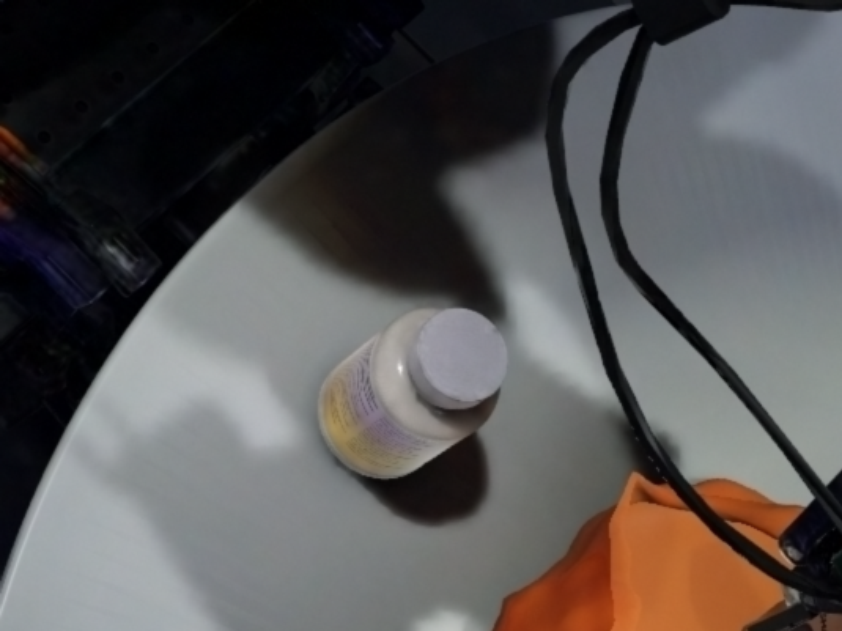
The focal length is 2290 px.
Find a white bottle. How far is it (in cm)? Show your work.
Pixel: (386, 425)
Opposite edges: (363, 344), (439, 452)
Apparent span = sqrt((439 - 363)**2 + (452 - 344)**2) = 132 px
True span ~ 5.4 cm
Distance from the camera = focal length * true span / apparent span = 2290 * 5.4 / 132 = 93.7 cm
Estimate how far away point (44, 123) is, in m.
1.09
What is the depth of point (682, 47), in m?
1.13
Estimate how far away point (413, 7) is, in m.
1.15
